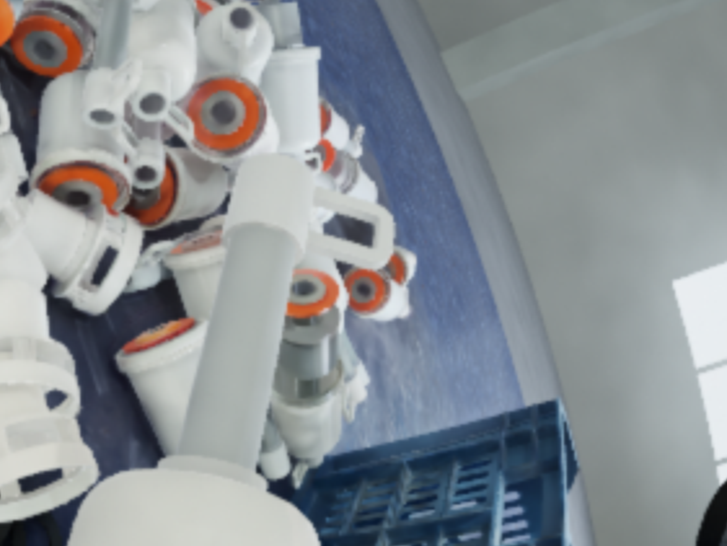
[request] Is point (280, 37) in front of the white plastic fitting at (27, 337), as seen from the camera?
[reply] no
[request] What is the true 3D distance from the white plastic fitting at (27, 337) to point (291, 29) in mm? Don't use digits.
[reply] four hundred eighty-two millimetres
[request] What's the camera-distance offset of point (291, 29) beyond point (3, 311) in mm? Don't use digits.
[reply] three hundred thirty-eight millimetres
